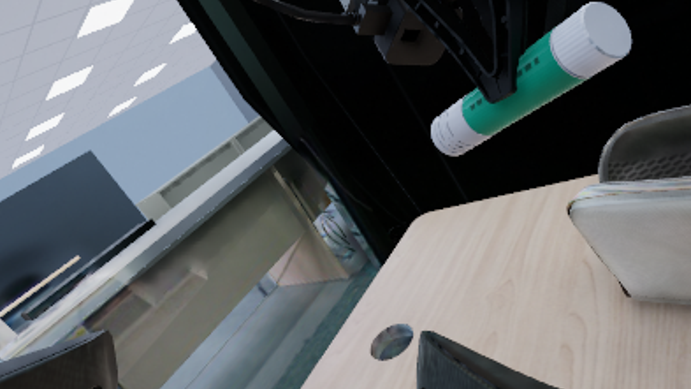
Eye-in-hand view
(1) quick q: the surface at 607,261 farther from cam than the surface at 512,169? Write 1 for yes and 0 for no.
Solution: 0
(2) Estimate the camera's range to the surface at 299,37. Answer in inches. Leave out the unit.
Solution: 58.6
(3) Compared with the surface at 424,81, is the surface at 361,11 closer to the camera? Write 1 for yes and 0 for no.
Solution: 1
(4) How much more distant from the viewpoint is the surface at 405,257 than the surface at 387,342? Answer in inches. Leave out the unit.
Solution: 4.2
(5) How far apart, point to point, are the surface at 512,169 and the surface at 361,11? Answer in inches. Leave out the unit.
Solution: 52.7
